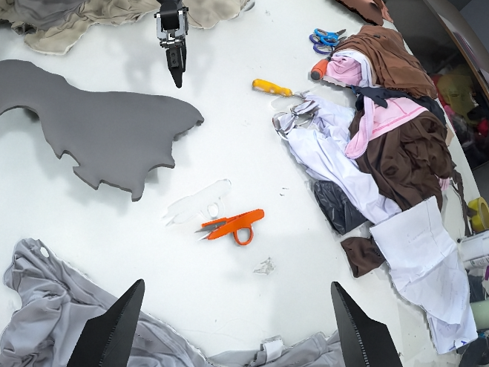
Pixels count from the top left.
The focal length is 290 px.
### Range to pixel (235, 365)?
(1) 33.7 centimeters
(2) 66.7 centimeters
(1)

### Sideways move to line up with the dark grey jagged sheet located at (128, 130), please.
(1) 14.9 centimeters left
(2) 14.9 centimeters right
(1)

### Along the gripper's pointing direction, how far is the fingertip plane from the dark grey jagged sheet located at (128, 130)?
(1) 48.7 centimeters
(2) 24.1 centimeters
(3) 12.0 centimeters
(2)

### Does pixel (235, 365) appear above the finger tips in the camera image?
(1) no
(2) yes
(1)

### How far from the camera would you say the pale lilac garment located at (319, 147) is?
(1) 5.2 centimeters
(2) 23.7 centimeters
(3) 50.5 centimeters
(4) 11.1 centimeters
(3)

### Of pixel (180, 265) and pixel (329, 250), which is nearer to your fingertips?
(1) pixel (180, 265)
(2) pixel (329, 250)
(1)

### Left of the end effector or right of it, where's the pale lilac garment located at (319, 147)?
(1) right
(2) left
(1)

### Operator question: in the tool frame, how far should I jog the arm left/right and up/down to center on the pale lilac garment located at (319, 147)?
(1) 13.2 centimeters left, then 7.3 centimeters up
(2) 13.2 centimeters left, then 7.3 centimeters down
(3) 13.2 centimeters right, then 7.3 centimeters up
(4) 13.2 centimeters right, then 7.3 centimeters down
(4)

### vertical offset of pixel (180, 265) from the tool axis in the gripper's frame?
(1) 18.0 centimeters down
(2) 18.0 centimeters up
(1)

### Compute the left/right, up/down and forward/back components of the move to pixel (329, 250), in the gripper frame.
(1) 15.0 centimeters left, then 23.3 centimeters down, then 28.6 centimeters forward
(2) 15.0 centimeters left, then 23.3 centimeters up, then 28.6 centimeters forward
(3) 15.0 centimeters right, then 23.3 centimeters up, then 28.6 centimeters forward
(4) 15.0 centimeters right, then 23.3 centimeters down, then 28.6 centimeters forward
(4)

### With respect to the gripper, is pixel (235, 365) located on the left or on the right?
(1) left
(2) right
(1)

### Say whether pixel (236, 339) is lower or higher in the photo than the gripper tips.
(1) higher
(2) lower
(2)

